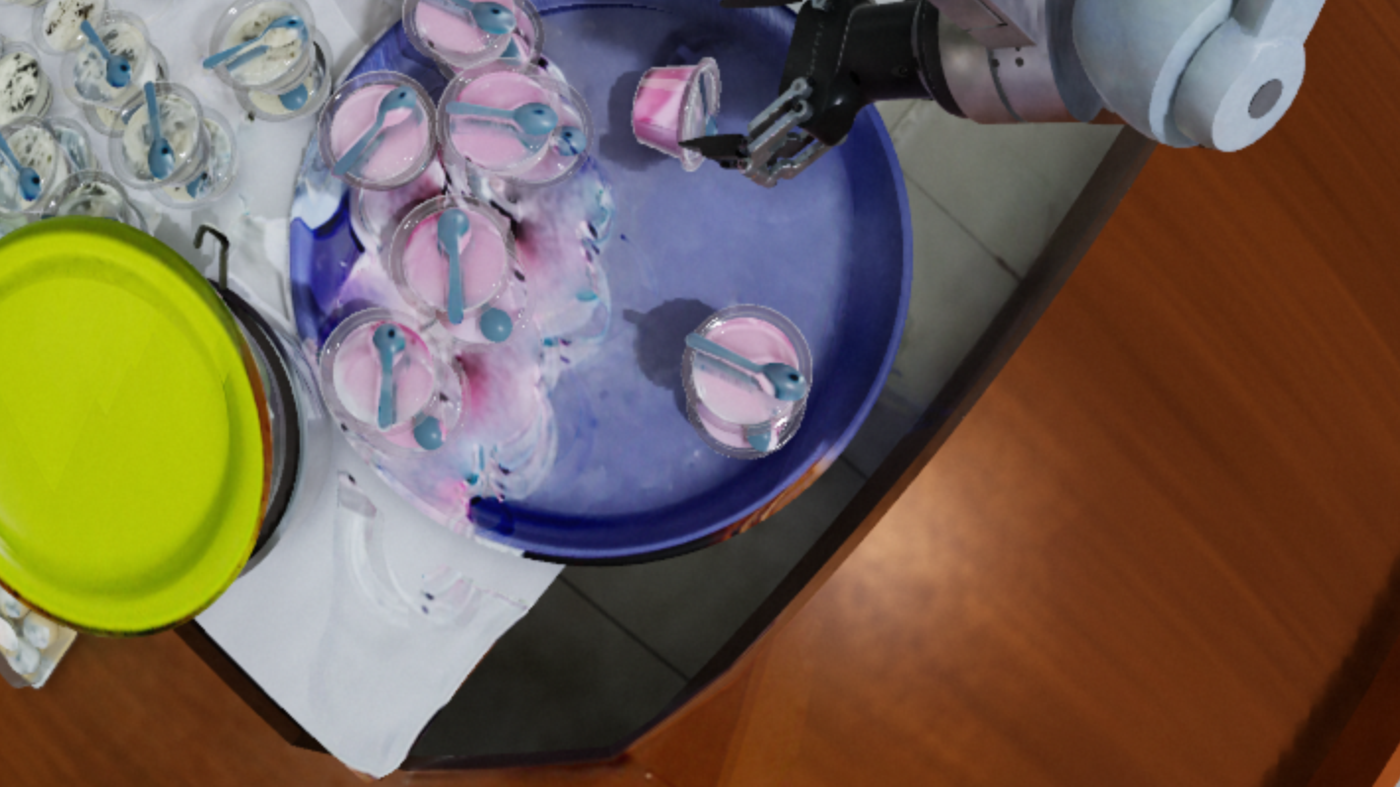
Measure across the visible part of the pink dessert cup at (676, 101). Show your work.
Actual size ≈ 6.2 cm
Opposite edges: (676, 67), (676, 157)
Size in the image = 157 - 67 = 90 px
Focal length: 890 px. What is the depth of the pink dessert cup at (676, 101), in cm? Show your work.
Distance = focal length · actual size / size in the image = 890 · 6.2 / 90 = 61.3 cm
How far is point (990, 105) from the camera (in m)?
0.357
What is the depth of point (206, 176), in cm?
59.5
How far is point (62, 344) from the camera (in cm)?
44.3
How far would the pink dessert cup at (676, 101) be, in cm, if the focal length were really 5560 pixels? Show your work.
Distance = focal length · actual size / size in the image = 5560 · 6.2 / 90 = 383.0 cm
